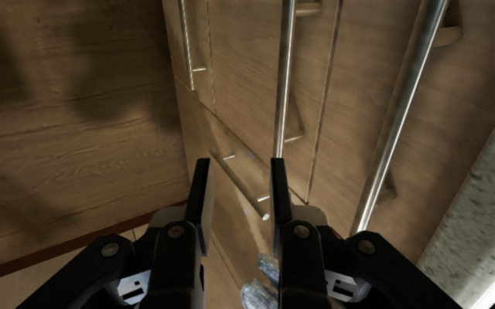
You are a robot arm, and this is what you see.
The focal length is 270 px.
Measured from the fingertips, the metal bar handle @ (188, 42) is 43 cm away.
Laterally, pixel (427, 83) lies away from the gripper tips by 12 cm to the right.
For the fingers to line up with pixel (439, 203), the hand should shift 14 cm to the right.
